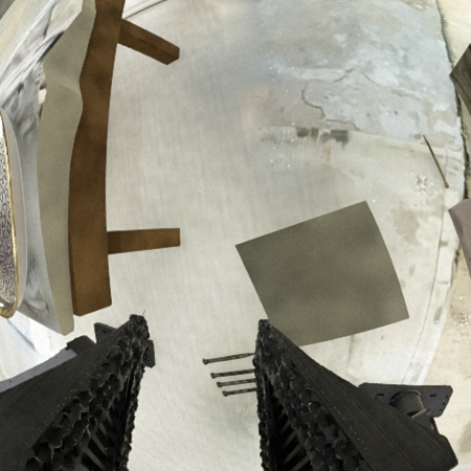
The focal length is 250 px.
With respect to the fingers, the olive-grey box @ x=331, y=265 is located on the right.
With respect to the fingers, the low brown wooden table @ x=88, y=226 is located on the left.
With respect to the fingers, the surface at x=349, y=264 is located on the right.
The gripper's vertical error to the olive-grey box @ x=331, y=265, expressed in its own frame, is 2.8 inches down.
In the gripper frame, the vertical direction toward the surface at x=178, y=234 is down.
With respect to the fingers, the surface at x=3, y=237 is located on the left.
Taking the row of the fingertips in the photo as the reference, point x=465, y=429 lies below it.
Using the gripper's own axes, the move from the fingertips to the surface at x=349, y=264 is 6.8 inches right, 2.6 inches down and 6.7 inches forward.
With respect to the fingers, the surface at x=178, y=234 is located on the left.
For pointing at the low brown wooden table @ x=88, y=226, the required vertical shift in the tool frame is down.
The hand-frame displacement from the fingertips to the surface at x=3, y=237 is 10.3 inches left, 1.0 inches down and 6.4 inches forward.
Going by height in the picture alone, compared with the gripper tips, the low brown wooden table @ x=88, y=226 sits higher.
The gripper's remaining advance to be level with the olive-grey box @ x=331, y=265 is 7.1 inches.
